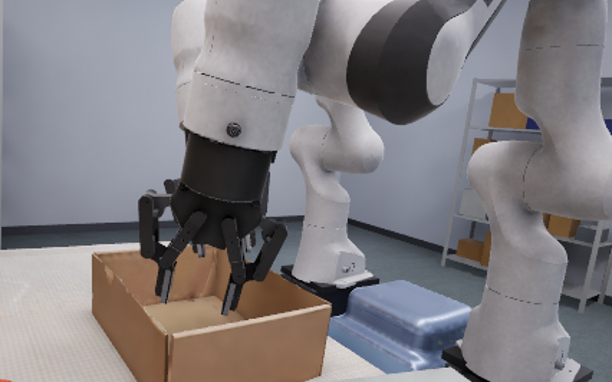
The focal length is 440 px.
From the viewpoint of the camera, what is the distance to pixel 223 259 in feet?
2.990

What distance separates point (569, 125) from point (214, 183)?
1.769 ft

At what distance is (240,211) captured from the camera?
1.284 ft

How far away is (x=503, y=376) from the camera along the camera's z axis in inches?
27.70

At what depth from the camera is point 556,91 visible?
649 millimetres

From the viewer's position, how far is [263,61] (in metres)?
0.332

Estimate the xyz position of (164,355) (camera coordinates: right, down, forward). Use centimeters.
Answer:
(-16.8, 19.5, 50.7)

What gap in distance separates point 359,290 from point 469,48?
0.725m

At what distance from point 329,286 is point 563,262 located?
51.2cm

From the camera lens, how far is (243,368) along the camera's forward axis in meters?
0.571

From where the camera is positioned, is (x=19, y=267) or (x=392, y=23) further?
(x=19, y=267)

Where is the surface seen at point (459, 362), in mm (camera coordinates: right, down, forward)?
(265, 299, 766)

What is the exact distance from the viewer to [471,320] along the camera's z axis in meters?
0.786

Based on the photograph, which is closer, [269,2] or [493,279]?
[269,2]

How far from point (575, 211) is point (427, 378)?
0.337m

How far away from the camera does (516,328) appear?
2.304ft

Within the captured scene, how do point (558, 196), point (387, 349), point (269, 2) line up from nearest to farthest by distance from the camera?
point (269, 2), point (558, 196), point (387, 349)

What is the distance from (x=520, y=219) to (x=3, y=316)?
0.886 metres

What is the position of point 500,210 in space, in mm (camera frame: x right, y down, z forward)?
(315, 32, 728)

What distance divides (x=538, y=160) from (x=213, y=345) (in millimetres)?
542

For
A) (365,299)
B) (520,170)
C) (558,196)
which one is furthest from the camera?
(365,299)

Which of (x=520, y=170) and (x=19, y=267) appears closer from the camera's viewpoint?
(x=520, y=170)

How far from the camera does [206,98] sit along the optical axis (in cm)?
33.8
